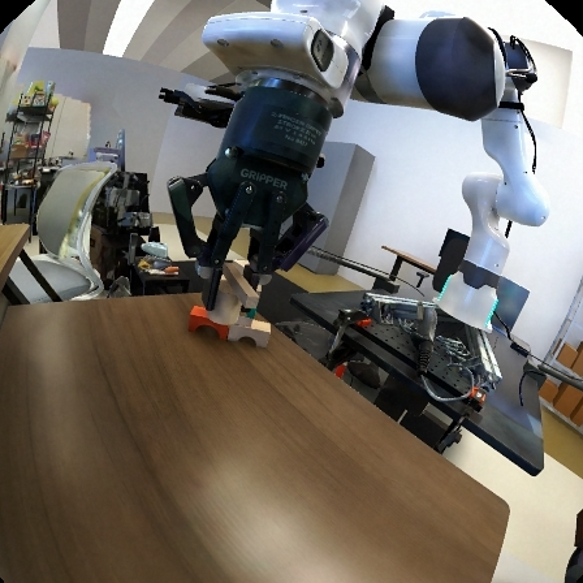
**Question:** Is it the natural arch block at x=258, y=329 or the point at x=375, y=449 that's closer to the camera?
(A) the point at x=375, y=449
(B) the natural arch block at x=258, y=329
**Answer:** (A) the point at x=375, y=449

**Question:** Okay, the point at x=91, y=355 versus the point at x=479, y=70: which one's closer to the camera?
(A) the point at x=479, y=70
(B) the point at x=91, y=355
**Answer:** (A) the point at x=479, y=70

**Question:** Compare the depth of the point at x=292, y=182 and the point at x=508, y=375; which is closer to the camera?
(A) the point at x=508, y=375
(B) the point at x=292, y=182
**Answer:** (B) the point at x=292, y=182

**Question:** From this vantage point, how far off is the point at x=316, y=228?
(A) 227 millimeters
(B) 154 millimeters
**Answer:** (A) 227 millimeters

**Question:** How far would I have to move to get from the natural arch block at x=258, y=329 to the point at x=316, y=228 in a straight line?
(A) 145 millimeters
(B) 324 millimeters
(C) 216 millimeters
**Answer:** (C) 216 millimeters

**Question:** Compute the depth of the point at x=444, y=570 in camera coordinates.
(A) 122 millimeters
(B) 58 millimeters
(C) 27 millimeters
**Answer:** (A) 122 millimeters

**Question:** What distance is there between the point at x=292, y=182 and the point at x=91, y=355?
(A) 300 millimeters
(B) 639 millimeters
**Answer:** (A) 300 millimeters

